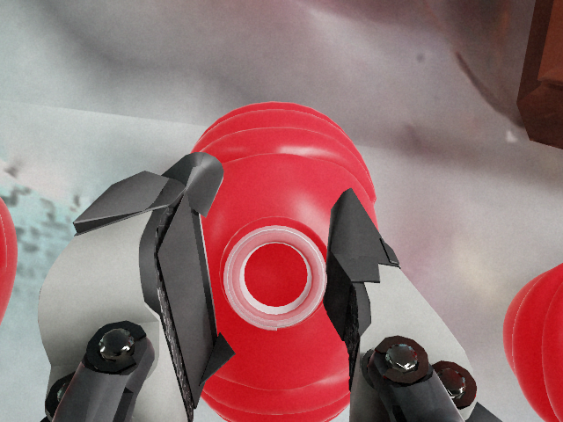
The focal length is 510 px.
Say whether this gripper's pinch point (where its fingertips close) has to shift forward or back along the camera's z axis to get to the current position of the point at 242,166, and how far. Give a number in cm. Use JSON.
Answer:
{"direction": "forward", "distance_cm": 2.3}

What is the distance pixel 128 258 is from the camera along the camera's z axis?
0.083 m

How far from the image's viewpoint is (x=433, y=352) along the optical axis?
9.4cm

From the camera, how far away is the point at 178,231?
9.4 centimetres

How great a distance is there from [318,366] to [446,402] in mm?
78

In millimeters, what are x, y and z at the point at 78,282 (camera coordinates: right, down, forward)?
(-33, 12, 82)

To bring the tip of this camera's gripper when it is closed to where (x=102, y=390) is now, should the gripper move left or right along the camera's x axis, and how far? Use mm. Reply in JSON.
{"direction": "left", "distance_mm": 23}

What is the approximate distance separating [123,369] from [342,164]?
4.62 inches

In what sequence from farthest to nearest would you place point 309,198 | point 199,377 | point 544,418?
point 544,418 > point 309,198 > point 199,377

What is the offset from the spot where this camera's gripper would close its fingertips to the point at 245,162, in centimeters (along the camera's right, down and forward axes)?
(-0.9, -1.7, 2.3)

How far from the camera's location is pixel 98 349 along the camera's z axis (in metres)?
0.076

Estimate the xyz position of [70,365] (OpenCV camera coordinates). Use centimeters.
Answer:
(-3.7, 2.7, 9.0)

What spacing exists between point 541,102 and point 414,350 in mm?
209

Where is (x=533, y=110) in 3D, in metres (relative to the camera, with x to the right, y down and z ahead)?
(0.127, -0.051, 0.256)

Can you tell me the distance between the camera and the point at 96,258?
0.274ft

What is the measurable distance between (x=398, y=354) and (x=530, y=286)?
0.638ft

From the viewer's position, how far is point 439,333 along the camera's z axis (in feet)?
0.317

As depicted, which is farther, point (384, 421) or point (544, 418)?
point (544, 418)

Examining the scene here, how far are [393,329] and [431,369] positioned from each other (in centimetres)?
1.5

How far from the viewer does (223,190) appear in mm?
153

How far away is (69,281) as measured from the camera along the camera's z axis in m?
0.082

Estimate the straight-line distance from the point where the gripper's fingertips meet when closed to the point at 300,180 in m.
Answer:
0.024

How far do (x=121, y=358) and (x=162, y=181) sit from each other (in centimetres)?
3.4

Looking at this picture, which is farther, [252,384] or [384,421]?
[252,384]

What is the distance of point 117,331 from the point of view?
0.077 metres

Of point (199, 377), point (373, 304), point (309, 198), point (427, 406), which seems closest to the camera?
point (427, 406)

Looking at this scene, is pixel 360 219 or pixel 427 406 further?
pixel 360 219
